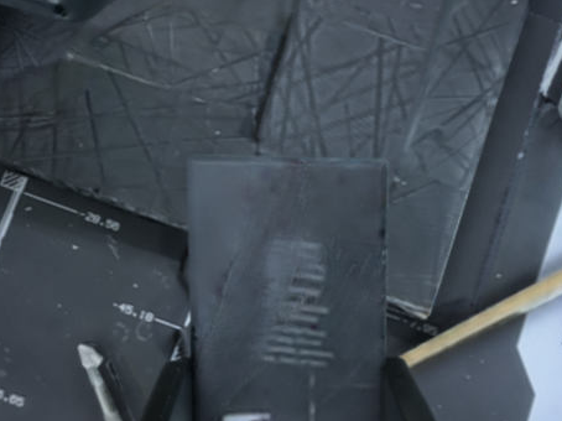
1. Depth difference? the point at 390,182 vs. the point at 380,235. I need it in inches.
Along the optical axis, the point at 390,182 lies beyond the point at 380,235 by 3.1 in.
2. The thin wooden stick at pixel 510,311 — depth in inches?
Seen from the camera, the thin wooden stick at pixel 510,311 lies at a depth of 8.4 in.
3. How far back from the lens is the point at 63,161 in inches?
The depth of the point at 63,161 is 7.7 in.
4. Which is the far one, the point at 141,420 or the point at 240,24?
Of the point at 141,420 and the point at 240,24, the more distant from the viewpoint is the point at 240,24.
